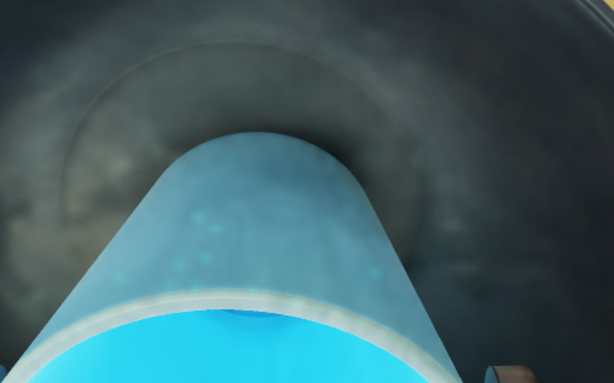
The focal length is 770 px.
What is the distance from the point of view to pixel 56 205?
0.18 m

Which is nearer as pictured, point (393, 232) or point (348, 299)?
point (348, 299)

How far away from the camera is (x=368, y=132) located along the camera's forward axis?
176 mm

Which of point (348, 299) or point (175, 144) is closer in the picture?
point (348, 299)

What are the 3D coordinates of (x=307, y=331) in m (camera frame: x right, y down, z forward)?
(0.000, 0.035, 0.191)

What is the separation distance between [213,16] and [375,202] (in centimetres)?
5.8

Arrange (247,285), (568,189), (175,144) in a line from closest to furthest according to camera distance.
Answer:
(247,285)
(568,189)
(175,144)

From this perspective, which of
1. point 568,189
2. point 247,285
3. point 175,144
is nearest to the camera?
point 247,285

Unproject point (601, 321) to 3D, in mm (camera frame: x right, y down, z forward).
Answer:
(60, 27, 159)

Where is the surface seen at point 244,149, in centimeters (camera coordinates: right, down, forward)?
(-1.3, -0.9, 15.8)

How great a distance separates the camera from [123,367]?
16.0 centimetres

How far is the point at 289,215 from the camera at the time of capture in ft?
0.41

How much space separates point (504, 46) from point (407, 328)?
64 millimetres

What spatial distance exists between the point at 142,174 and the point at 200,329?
4.1cm

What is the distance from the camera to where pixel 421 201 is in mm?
184

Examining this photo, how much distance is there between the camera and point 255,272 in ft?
0.33

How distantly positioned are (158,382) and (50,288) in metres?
0.04

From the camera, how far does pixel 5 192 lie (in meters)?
0.17

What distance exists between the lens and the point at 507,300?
0.18 meters

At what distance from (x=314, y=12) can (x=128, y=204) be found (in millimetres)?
65

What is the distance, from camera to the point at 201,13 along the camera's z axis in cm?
16.0

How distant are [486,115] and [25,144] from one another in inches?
4.00

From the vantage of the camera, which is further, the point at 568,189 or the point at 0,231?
the point at 0,231
